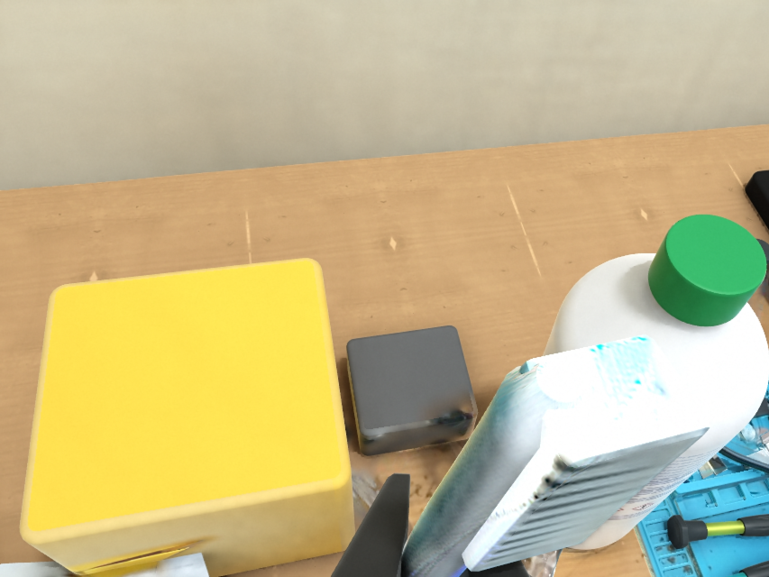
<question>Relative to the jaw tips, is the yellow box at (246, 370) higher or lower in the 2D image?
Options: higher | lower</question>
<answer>higher</answer>
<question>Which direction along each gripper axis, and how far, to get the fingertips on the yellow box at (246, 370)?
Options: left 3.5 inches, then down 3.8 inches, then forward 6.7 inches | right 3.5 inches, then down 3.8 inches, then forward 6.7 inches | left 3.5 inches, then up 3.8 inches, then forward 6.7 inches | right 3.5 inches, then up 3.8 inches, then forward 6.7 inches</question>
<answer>left 3.5 inches, then down 3.8 inches, then forward 6.7 inches</answer>
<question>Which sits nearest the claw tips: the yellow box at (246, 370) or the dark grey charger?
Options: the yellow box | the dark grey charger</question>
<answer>the yellow box</answer>
